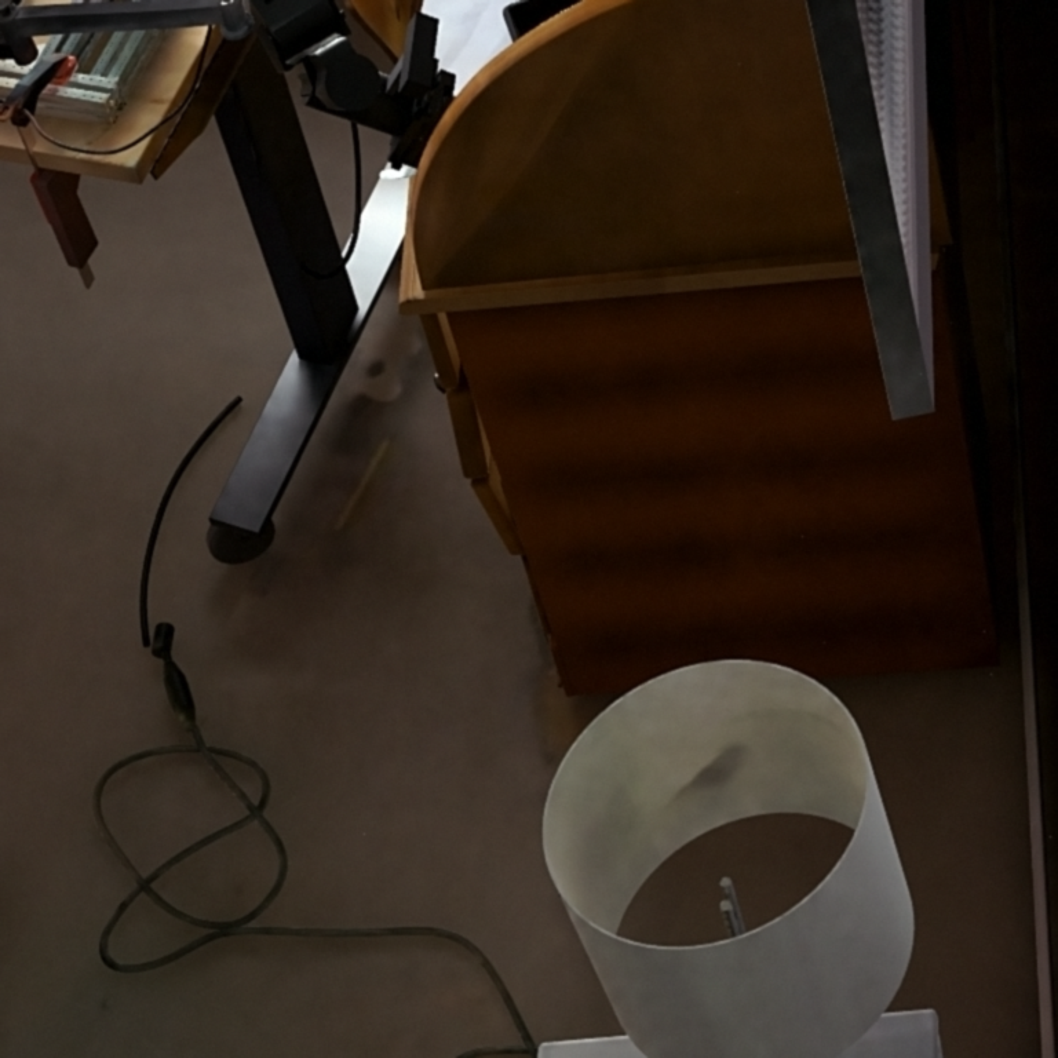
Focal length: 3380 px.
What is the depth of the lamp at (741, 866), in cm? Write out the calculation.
Physical span ~ 24.4 cm
Opposite edges: (570, 918), (888, 823)
Span in pixels = sqrt((888 - 570)**2 + (918 - 823)**2) = 332 px
Distance from the camera = focal length * physical span / span in pixels = 3380 * 24.4 / 332 = 248.4 cm
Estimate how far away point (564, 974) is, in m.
3.902
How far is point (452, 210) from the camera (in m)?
3.431
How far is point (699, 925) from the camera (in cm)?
390.8
